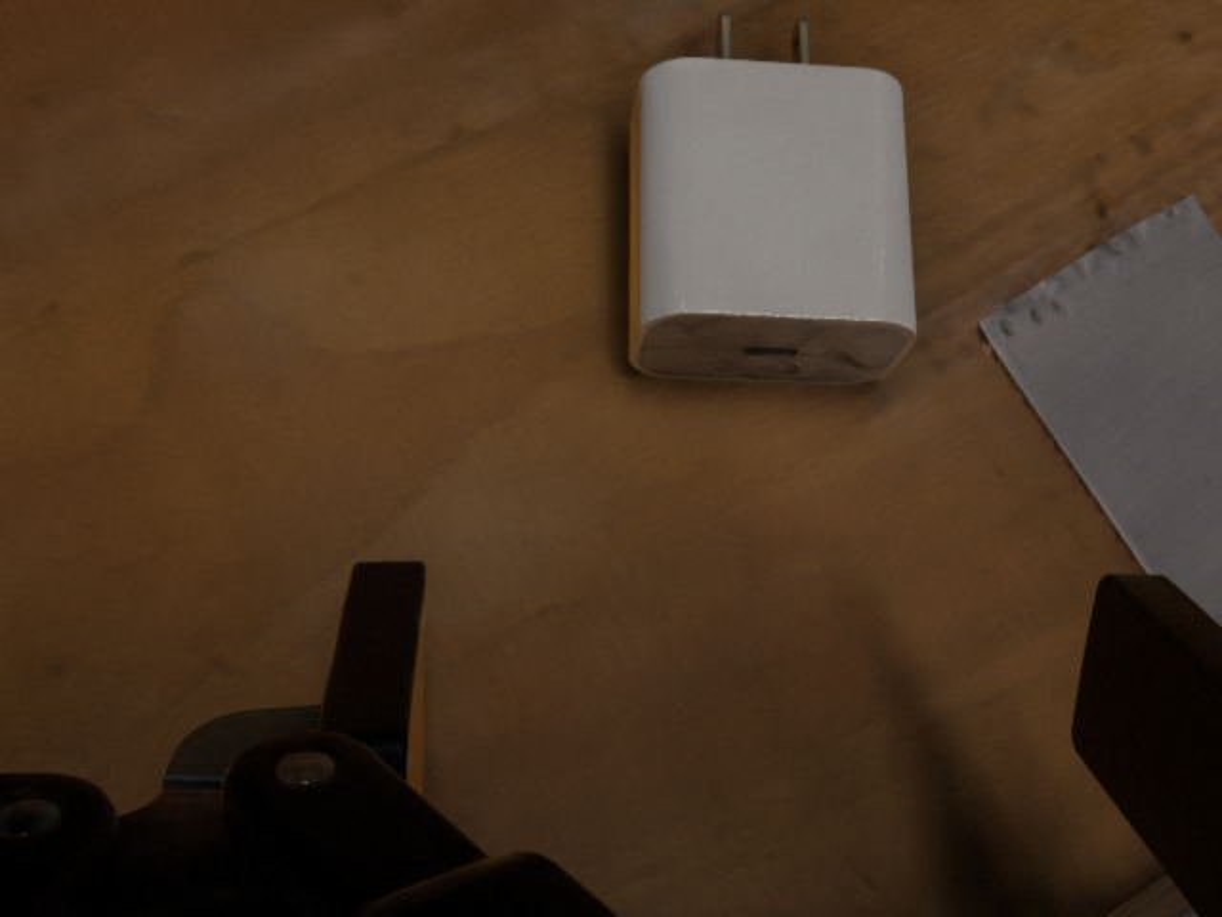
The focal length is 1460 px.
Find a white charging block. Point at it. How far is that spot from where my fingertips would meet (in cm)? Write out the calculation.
Where the fingertips would meet: pixel (743, 613), depth ~ 16.6 cm
White charging block: pixel (739, 195), depth ~ 21.3 cm
Ahead = object depth - fingertip depth = 21.3 - 16.6 = 4.7 cm
Right of the fingertips ~ 0.4 cm
Down from the fingertips ~ -5.6 cm
Distance = sqrt(ahead**2 + right**2 + down**2) = sqrt(4.7**2 + 0.4**2 + (-5.6)**2) = 7.3 cm
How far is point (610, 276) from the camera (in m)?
0.238
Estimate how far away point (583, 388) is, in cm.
23.1
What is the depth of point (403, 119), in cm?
24.2
